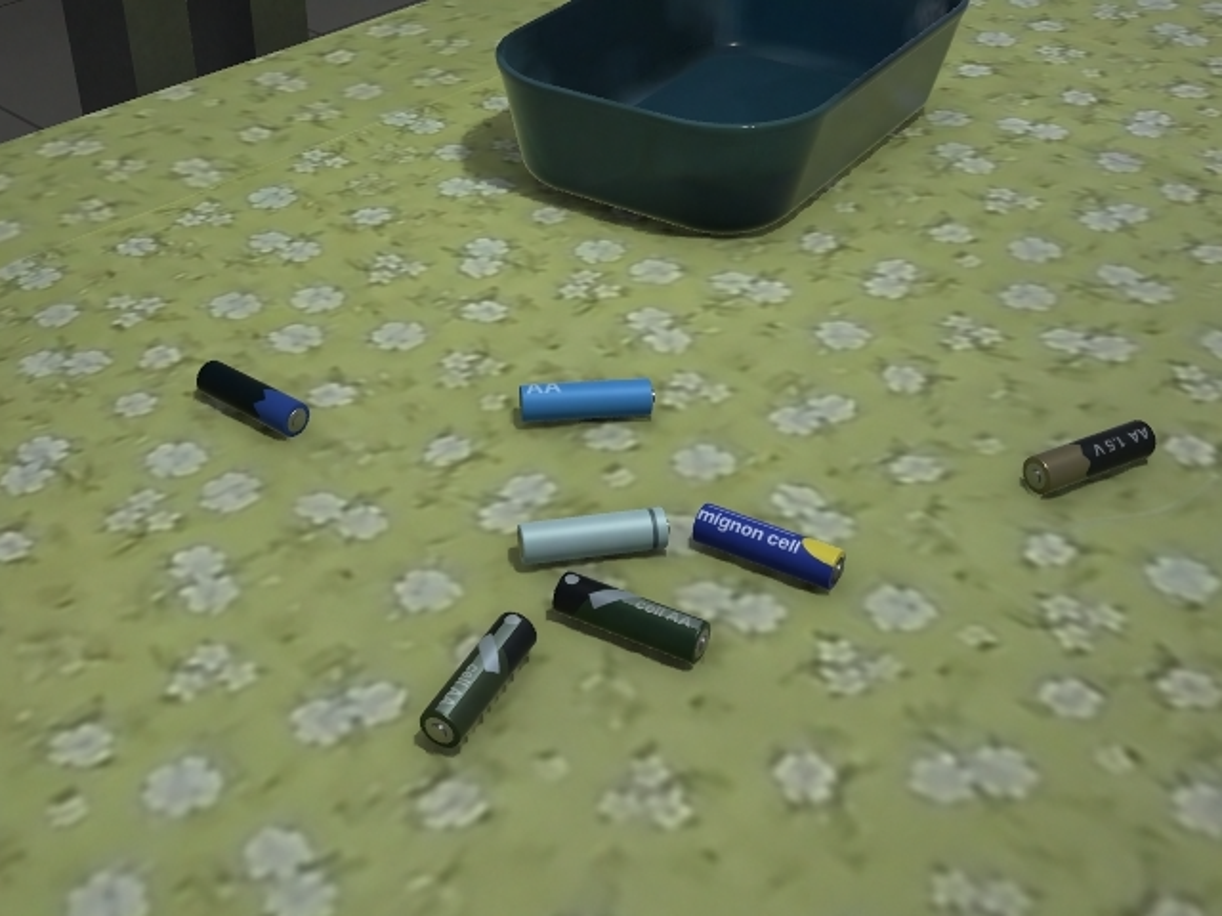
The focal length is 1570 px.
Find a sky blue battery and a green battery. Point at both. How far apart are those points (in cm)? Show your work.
Sky blue battery: pixel (537, 403), depth ≈ 58.3 cm
Green battery: pixel (657, 619), depth ≈ 48.0 cm
Offset in the image plane ≈ 7.7 cm
Depth offset = 58.3 − 48.0 = 10.3 cm
Total distance = √(offset in the image plane² + depth offset²) = √(7.7² + 10.3²) = 12.9 cm
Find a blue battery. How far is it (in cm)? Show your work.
Pixel: (821, 567)
Edges: (695, 519), (842, 572)
Size in the image = √((842 − 695)² + (572 − 519)²) = 156 px
Physical size ≈ 5.1 cm
Depth = focal length × physical size / size in the image = 1570 × 5.1 / 156 = 51.3 cm
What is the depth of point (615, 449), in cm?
57.6
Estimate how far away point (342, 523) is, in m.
0.544
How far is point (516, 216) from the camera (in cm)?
73.0
